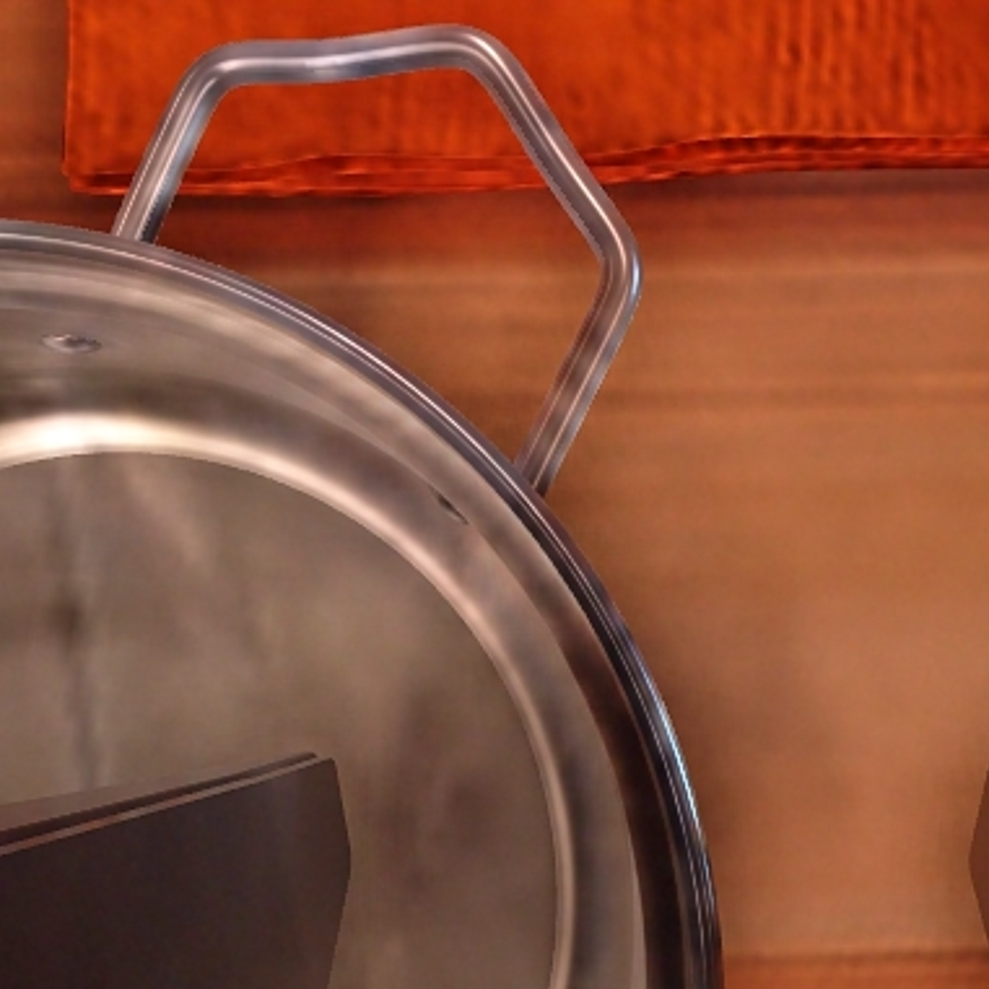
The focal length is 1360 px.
How far laterally do the gripper fingers have to travel to be aligned with the surface at (883,390), in inches?
Answer: Right by 0.8 in
So if I just push forward from here, do I pass within 0.84 in of the surface at (673,71)? Reply YES or NO.
Answer: NO
Looking down the gripper's axis, how far ahead of the tips is the surface at (673,71), in inches?
Answer: Approx. 1.7 in
